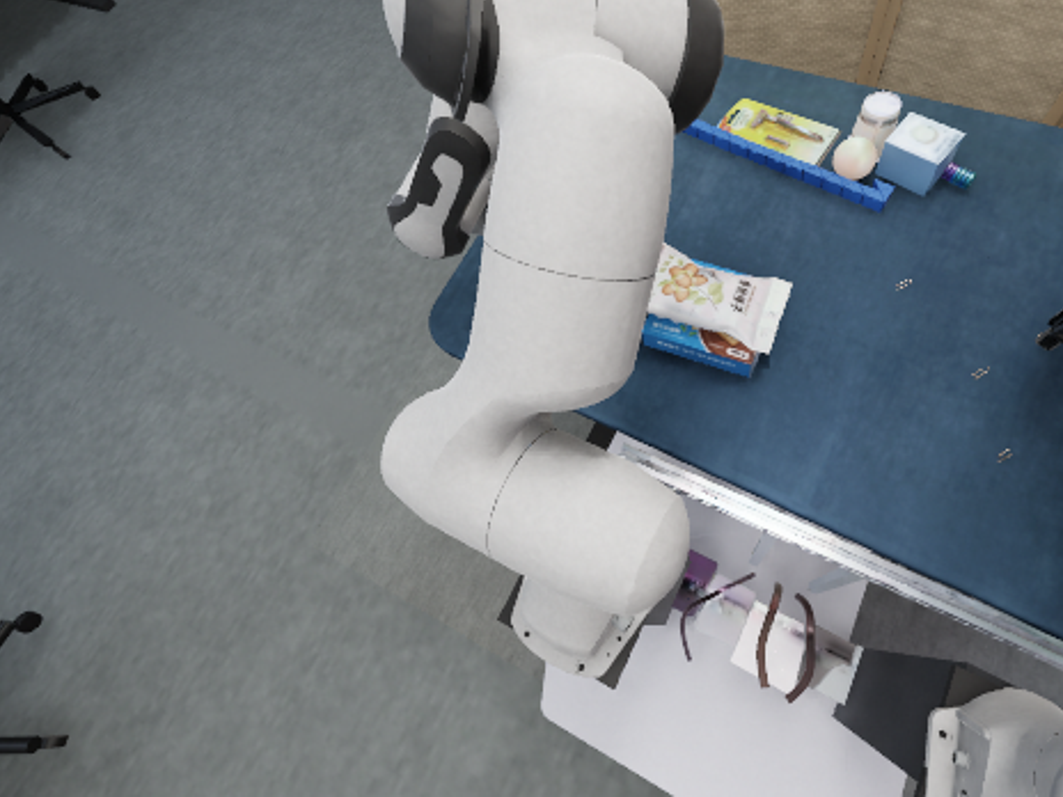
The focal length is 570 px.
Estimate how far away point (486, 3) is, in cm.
30.1
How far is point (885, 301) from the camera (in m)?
0.825
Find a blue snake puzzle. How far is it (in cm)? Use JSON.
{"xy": [745, 147], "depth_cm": 94.6}
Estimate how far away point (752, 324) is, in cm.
77.6
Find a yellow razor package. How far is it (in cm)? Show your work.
Position in the image: (809, 145)
Edge pixels: (726, 113), (831, 148)
Size in pixels = sqrt((831 - 726)**2 + (148 - 113)**2) = 111 px
Physical size ~ 19.5 cm
Distance = focal length * physical size / size in pixels = 570 * 19.5 / 111 = 100.1 cm
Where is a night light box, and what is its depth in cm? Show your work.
Position in the image: (931, 152)
Edge pixels: (888, 138), (945, 167)
Size in pixels = sqrt((945 - 888)**2 + (167 - 138)**2) = 64 px
Physical size ~ 9.5 cm
Distance = focal length * physical size / size in pixels = 570 * 9.5 / 64 = 84.6 cm
